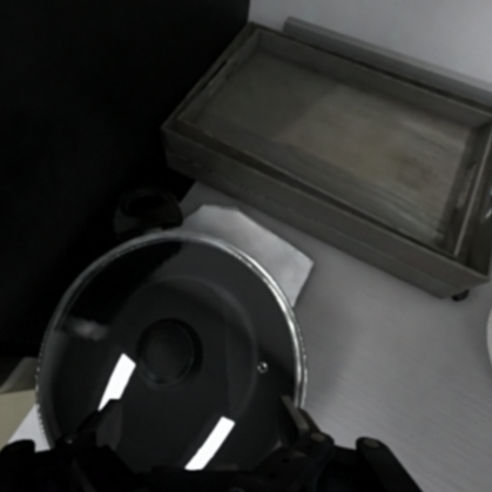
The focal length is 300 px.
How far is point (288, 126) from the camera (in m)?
0.48
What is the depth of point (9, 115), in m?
0.24
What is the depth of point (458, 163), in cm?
44.7
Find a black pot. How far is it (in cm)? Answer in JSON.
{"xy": [127, 222], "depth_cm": 34.5}
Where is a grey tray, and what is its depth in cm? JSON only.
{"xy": [479, 253], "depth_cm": 37.1}
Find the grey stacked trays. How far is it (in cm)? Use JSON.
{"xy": [238, 195], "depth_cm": 46.7}
